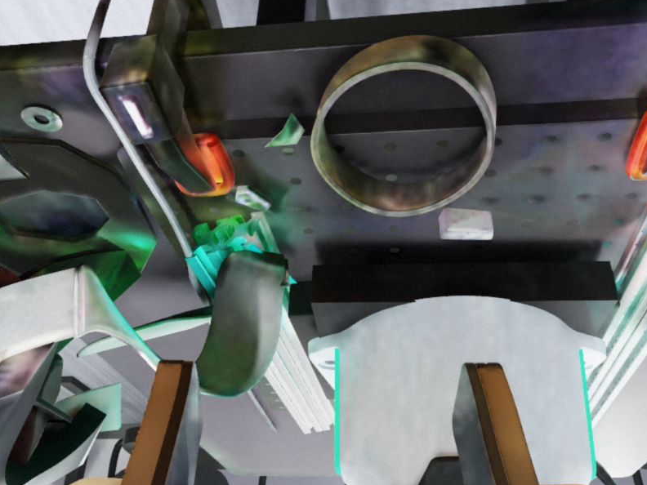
**Can you tell how far the tape roll at <470, 79> is from the camera in cm?**
27.4 centimeters

**distance camera the washer at <57, 123>
Report lengths in cm.**
33.5 centimeters

**Looking at this photo, would you say pixel <180, 461> is nearer to the camera than pixel <602, 33>? (Y/N)**
Y

